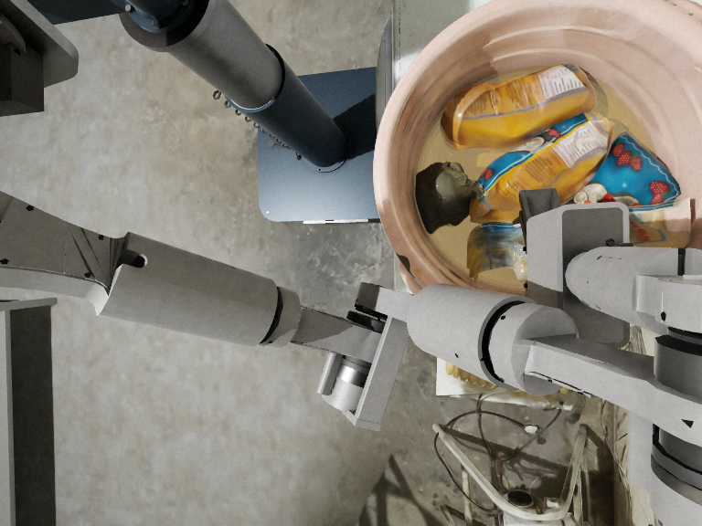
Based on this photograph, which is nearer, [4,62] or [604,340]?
[604,340]

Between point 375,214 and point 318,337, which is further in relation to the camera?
point 375,214

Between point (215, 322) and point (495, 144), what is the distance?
467mm

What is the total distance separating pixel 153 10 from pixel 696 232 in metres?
0.757

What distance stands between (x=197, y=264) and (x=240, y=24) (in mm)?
583

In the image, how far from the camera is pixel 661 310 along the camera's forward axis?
146 millimetres

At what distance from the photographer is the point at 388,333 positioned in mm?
359

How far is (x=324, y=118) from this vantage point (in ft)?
3.734

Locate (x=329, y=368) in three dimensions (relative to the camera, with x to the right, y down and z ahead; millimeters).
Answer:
(-20, 101, 374)

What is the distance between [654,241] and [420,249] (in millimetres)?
273

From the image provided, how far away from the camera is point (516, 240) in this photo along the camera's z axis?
0.531 m

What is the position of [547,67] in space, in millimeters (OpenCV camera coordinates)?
(269, -267, 536)

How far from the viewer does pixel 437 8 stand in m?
0.637

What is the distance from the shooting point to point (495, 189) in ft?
1.757

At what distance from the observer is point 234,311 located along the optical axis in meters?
0.287

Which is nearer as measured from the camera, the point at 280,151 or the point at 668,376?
the point at 668,376

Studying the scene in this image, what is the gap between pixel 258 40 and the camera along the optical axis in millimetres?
749
